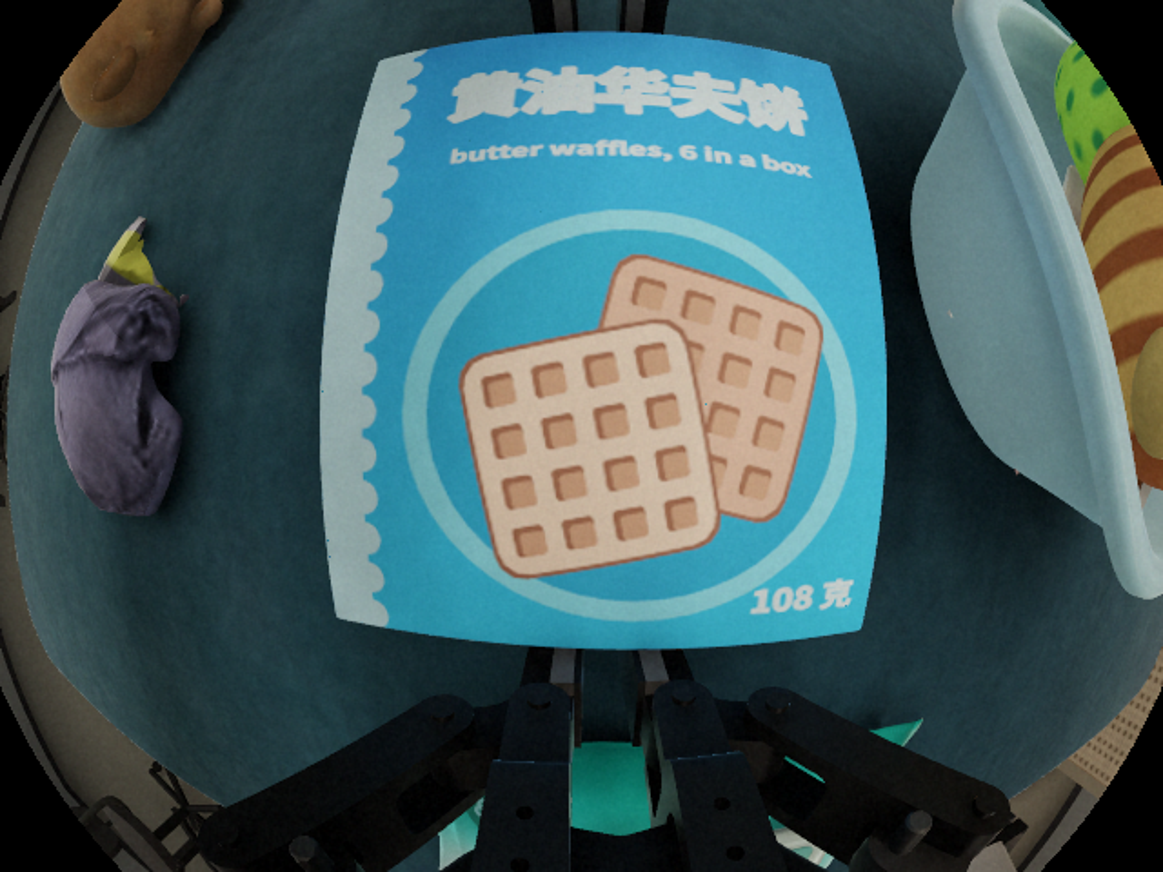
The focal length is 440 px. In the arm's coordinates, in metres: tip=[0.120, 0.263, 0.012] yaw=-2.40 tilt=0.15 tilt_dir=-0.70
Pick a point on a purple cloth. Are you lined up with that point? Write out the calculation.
Purple cloth: at (102, 366)
Spot straight below the gripper: (600, 604)
Error right in the picture ≈ -0.220 m
Error up in the picture ≈ 0.088 m
Picture right, in the arm's axes = (cos(yaw), sin(yaw)) = (cos(-2.40), sin(-2.40)) = (-0.737, -0.675)
Picture up, in the arm's axes = (-sin(yaw), cos(yaw)) = (0.675, -0.737)
Move = error right * picture right + error up * picture up = -0.220 * (-0.737, -0.675) + 0.088 * (0.675, -0.737) = (0.222, 0.084) m
Target = tip + move = (0.120, 0.263) + (0.222, 0.084) = (0.342, 0.347) m
Length of the move = sqrt(0.222^2 + 0.084^2) = 0.237 m
Lined up (within 0.02 m)? 0.237 >= 0.02, so no
